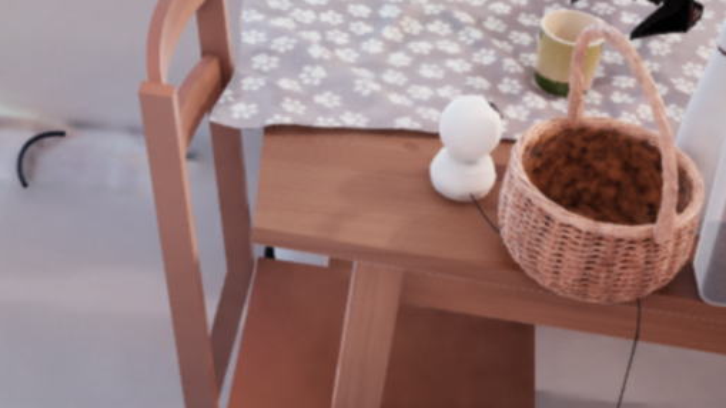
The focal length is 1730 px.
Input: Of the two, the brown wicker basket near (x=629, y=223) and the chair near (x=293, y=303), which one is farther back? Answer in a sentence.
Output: The chair sits farther back.
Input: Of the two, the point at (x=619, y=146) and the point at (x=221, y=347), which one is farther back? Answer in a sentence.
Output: The point at (x=221, y=347) sits farther back.
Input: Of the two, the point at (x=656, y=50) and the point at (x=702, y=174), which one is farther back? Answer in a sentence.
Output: The point at (x=656, y=50) sits farther back.
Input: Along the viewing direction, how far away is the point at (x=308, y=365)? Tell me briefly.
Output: Roughly 2.07 m.
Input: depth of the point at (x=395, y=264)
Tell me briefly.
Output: Looks like 1.83 m.
